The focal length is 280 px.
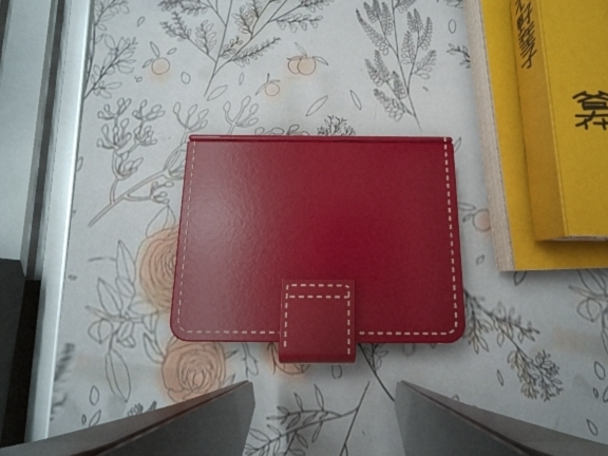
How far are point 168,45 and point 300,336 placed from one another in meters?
0.148

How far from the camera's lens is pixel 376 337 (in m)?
0.097

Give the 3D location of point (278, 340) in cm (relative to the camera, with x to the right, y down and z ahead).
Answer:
(-0.8, 4.0, 10.1)

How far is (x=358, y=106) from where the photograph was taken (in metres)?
0.130

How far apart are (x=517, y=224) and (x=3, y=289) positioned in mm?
202

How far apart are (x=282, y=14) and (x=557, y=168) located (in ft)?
0.459

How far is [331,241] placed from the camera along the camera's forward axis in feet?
0.343

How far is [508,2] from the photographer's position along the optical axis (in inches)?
4.57

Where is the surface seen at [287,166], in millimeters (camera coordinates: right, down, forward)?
(-5, -24, 111)

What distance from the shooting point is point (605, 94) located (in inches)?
3.52

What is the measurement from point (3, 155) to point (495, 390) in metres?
0.240

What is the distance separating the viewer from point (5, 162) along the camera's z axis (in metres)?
0.146

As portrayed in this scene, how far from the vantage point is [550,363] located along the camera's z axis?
0.340ft

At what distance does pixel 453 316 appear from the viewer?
0.096m

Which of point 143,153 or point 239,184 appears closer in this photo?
point 239,184

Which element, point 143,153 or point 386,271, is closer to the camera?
point 386,271

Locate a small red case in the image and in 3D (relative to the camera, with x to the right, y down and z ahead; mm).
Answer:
(319, 224), at (7, -1, 106)
